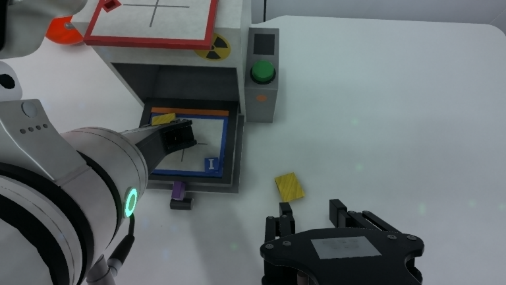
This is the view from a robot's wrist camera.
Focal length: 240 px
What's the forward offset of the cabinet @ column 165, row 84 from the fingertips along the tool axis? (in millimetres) 171 millimetres
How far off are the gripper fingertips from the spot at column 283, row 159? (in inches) 5.4 inches
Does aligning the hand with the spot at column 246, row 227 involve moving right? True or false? false
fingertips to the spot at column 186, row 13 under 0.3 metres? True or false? true
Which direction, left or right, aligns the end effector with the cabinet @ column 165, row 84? left
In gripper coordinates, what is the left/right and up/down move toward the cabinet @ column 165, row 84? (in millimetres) left by 173 millimetres, up by 123 millimetres
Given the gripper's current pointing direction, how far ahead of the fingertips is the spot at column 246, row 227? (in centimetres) 9.2 centimetres
